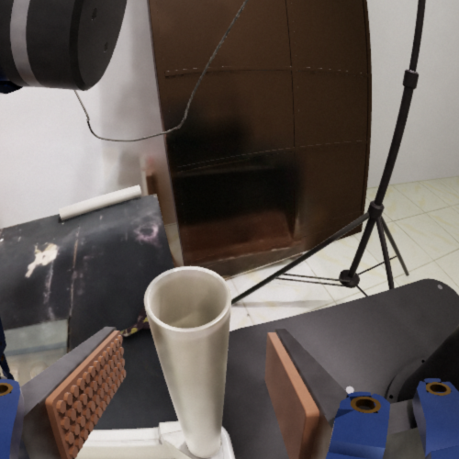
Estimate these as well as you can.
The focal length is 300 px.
### Lateral offset direction of the surface at 445,368 relative to the TCP: left or right?
right

### What is the vertical displacement of the surface at 445,368 from the gripper axis in the gripper frame, in m? Positive means down.
0.090

### Is the surface at 445,368 still farther away than 0.06 meters along the line the tool tip is pointing? Answer yes or no.
yes

